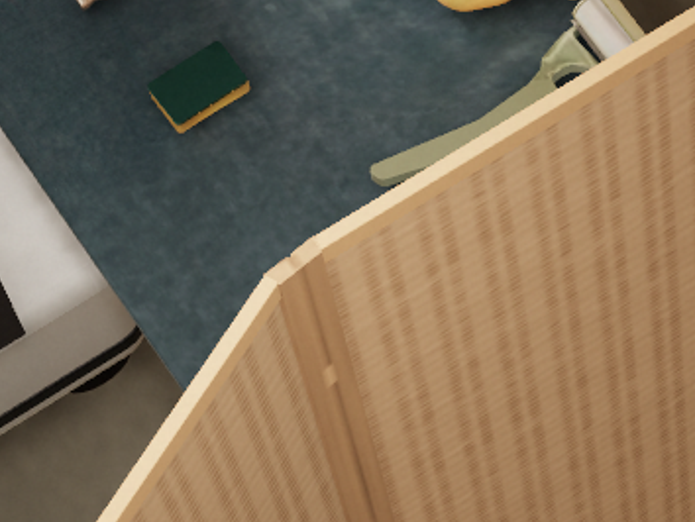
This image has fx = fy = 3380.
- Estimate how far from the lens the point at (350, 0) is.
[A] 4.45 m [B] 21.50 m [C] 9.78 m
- A
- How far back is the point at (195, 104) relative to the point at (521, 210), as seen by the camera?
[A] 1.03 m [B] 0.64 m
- A
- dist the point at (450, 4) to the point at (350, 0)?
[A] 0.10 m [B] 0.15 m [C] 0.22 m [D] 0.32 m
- B
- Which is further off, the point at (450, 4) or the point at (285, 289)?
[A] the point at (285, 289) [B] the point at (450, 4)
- B
